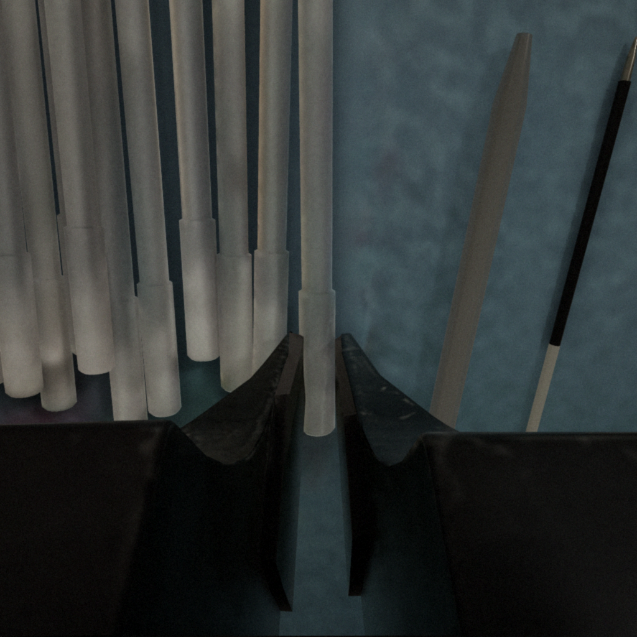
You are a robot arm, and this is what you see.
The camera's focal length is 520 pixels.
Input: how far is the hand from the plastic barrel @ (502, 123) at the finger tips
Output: 7.4 centimetres
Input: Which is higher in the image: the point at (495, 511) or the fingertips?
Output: the fingertips
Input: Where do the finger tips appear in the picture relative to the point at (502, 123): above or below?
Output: below
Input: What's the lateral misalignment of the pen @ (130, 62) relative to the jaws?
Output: 4.8 centimetres to the left
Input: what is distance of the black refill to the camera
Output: 13.9 centimetres
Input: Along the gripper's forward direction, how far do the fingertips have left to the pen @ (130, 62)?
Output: 5.2 centimetres
